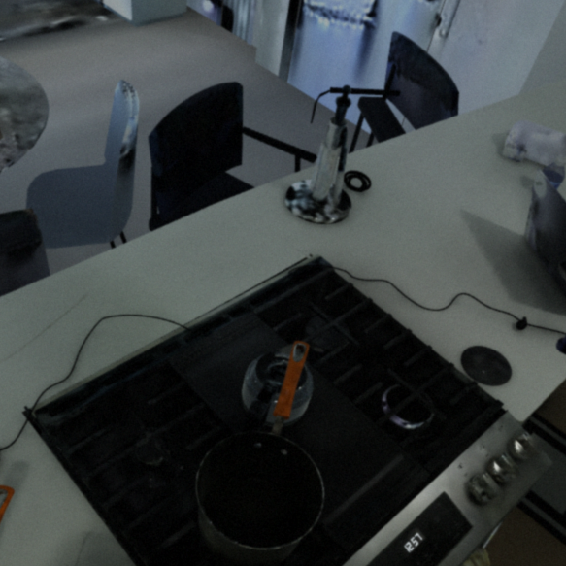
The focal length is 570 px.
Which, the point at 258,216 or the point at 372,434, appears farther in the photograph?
the point at 258,216

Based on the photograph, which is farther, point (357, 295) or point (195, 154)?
point (195, 154)

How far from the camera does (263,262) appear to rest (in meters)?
1.42

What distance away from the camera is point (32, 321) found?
1.17 m

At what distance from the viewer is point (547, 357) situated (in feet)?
4.38

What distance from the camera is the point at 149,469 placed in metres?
0.99

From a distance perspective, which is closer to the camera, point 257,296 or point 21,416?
point 21,416

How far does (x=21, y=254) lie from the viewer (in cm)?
141.7

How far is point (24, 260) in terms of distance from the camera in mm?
1430

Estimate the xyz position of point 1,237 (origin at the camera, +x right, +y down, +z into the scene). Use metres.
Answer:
(-0.678, -0.110, 1.357)

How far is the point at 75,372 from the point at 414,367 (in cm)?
72.0

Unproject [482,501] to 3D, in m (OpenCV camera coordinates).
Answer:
(0.367, 0.402, 1.038)

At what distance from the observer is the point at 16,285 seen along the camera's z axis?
1445 millimetres

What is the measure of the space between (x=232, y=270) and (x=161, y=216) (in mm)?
547

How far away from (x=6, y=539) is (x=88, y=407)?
0.856ft

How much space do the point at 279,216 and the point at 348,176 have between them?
257 mm

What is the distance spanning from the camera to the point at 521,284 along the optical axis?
1.51 m
